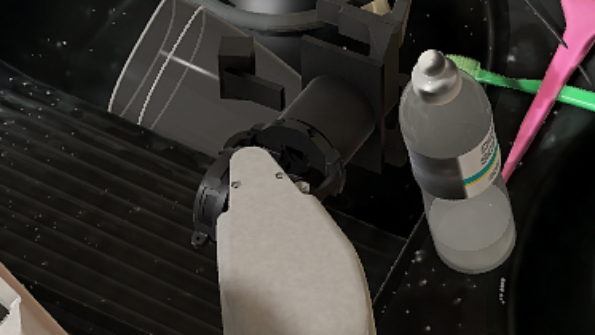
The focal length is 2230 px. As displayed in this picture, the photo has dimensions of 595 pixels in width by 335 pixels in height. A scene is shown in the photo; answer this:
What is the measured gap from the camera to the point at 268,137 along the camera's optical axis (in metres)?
1.56

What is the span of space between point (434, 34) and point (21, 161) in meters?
0.38

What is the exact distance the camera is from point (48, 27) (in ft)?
6.64

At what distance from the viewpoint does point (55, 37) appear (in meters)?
2.03

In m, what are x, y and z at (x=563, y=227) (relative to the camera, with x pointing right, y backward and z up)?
(0.214, -1.788, -0.048)

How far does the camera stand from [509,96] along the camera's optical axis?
1.77 metres

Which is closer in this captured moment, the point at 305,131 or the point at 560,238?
the point at 305,131

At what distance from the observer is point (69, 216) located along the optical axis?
72.25 inches

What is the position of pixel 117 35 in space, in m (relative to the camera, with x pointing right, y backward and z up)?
(-0.165, -2.047, 0.121)

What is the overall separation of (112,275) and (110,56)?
12.72 inches

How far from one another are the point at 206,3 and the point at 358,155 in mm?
421

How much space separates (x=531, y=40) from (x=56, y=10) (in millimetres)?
474

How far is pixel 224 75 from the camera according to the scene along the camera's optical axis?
5.315ft

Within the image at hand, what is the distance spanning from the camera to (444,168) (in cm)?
155.2

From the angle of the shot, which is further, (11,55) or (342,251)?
(11,55)

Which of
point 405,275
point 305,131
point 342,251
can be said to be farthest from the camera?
point 405,275

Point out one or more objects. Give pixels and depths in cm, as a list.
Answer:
- clear bottle [449, 157]: 153.8 cm
- grey hose [267, 19]: 200.7 cm

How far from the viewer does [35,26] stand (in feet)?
6.61
